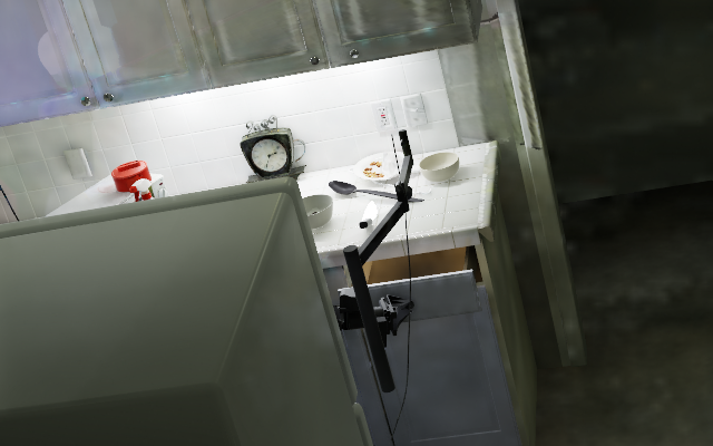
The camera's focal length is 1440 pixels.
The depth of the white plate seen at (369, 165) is four hundred eighty-nine centimetres.
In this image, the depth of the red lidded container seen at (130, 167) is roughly four hundred seventy-three centimetres.
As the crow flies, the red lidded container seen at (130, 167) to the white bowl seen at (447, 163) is one hundred four centimetres.
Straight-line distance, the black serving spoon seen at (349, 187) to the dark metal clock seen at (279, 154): thirty-one centimetres.
